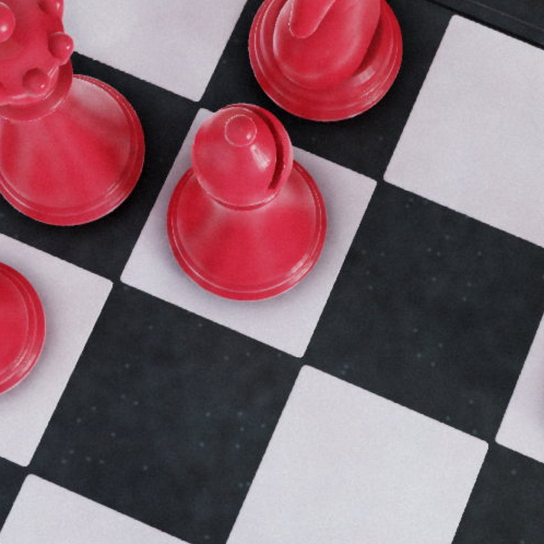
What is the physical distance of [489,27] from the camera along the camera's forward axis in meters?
0.129

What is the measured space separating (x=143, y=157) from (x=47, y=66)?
31mm

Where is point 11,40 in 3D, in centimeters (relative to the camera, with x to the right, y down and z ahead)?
(-2.1, -1.9, 9.2)

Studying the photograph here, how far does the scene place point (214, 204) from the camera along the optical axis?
0.110 meters

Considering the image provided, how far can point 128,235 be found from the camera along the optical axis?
0.124m

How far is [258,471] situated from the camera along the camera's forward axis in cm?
11.9

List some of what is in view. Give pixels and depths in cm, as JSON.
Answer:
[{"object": "red knight", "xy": [336, 27], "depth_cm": 11.1}, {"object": "red bishop", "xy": [221, 237], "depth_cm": 11.4}, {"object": "red queen", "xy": [93, 133], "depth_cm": 11.5}]

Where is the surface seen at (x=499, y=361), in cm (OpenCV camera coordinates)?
(2.4, 1.0, 12.1)

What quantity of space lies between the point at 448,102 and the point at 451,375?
3.0cm

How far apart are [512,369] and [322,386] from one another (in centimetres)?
2.0

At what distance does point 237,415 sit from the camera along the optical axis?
120 mm

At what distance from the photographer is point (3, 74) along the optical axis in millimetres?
93

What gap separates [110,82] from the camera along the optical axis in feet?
0.418

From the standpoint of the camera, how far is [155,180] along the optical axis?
125mm
